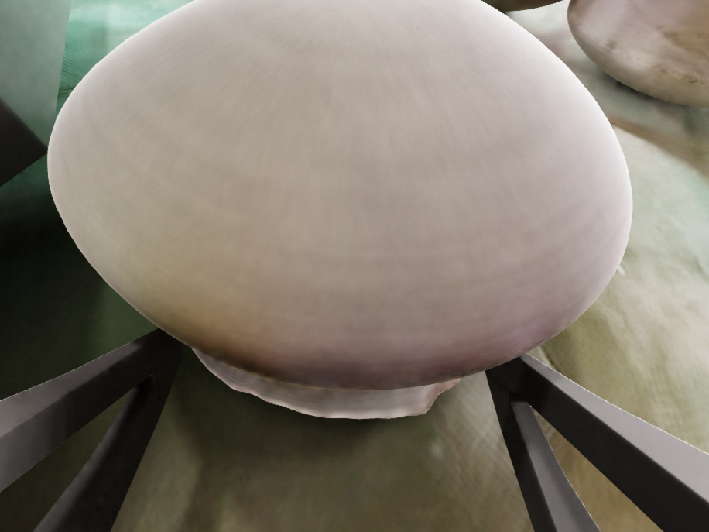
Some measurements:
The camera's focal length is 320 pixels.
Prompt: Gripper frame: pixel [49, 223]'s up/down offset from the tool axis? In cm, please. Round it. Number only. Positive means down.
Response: -1

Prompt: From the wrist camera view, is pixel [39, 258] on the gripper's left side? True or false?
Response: True

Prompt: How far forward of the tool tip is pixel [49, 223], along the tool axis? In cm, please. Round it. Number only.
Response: 8

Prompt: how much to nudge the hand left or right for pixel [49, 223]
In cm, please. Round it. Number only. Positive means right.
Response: -16

